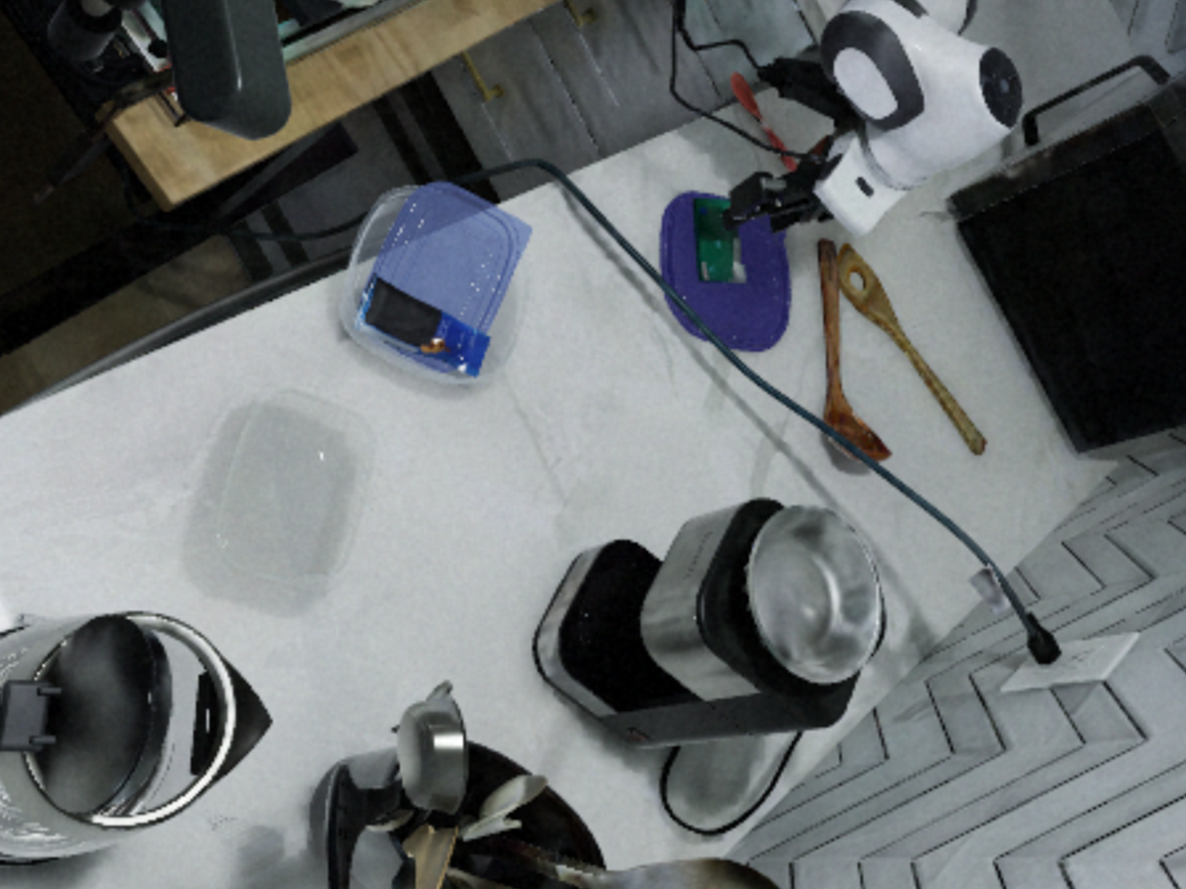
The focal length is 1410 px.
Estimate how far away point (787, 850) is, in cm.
125.5
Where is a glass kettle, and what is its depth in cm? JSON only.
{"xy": [33, 781], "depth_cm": 77.0}
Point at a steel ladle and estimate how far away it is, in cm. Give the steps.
Location: (438, 723)
Edge pixels: (425, 701), (441, 809)
Span in the image = sqrt((441 - 425)^2 + (809 - 701)^2) = 109 px
Actual span: about 6.4 cm
Distance = focal length * actual span / span in the image = 1410 * 6.4 / 109 = 82.8 cm
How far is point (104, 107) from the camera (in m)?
1.333
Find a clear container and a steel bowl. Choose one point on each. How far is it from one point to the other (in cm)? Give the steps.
Clear container: at (284, 522), depth: about 113.5 cm
Steel bowl: at (784, 583), depth: about 112.0 cm
Difference across the image: about 40.4 cm
Depth difference = 113.5 - 112.0 = 1.5 cm
Distance = sqrt(difference across the image^2 + depth difference^2) = sqrt(40.4^2 + 1.5^2) = 40.4 cm
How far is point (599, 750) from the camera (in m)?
1.260
